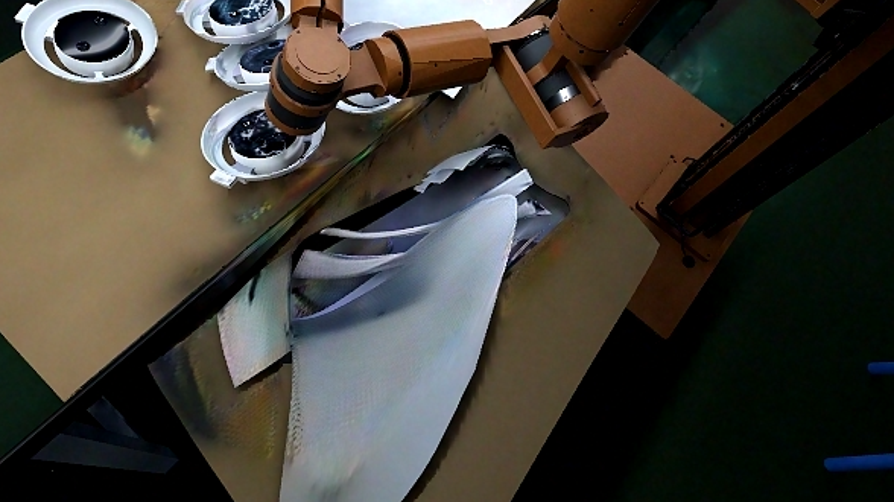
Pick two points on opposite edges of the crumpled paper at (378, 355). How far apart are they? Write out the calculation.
Physical size: about 29.1 cm
Opposite edges: (275, 258), (449, 422)
Apparent size = sqrt((449 - 275)^2 + (422 - 258)^2) = 239 px
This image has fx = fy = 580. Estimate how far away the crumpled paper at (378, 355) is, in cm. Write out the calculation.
Depth = focal length * physical size / apparent size = 580 * 29.1 / 239 = 70.6 cm
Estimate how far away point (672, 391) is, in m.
1.421
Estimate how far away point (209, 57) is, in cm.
78.5
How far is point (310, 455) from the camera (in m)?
0.665
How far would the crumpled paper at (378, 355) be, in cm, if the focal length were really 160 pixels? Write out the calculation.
Depth = focal length * physical size / apparent size = 160 * 29.1 / 239 = 19.5 cm
